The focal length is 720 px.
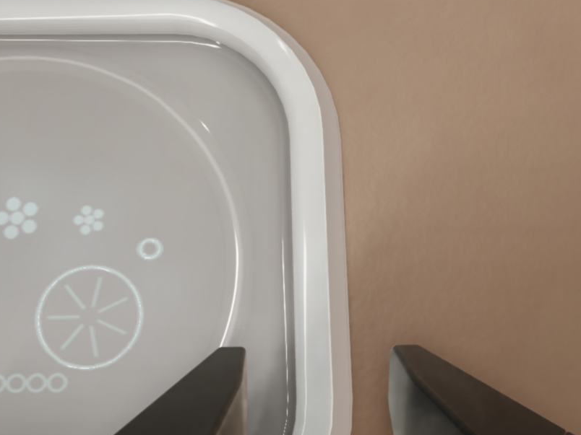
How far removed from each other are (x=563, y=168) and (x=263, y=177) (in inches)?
2.45

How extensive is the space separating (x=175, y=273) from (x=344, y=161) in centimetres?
4.1

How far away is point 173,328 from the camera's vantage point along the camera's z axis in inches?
5.36

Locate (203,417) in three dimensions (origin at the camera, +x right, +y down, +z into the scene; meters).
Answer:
(-0.010, 0.022, 0.079)

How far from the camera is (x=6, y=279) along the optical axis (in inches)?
5.42

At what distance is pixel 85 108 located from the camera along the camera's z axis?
0.147 meters

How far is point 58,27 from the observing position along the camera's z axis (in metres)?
0.148

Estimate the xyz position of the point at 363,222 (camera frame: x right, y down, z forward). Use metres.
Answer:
(0.015, 0.001, 0.145)

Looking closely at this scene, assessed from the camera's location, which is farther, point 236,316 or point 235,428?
point 236,316

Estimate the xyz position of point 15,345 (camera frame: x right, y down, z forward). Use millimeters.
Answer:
(-51, 24, 134)

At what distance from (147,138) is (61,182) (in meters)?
0.019

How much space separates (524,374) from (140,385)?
73mm

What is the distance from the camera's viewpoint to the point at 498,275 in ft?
0.468

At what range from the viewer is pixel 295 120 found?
14.1 cm

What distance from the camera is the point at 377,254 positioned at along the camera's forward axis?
143mm

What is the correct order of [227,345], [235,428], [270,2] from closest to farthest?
[235,428] < [227,345] < [270,2]

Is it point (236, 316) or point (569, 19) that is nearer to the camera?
point (236, 316)

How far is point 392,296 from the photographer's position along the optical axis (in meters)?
0.141

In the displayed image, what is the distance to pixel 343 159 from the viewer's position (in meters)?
0.148

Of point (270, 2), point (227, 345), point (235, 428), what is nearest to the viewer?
point (235, 428)

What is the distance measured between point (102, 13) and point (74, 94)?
17 mm
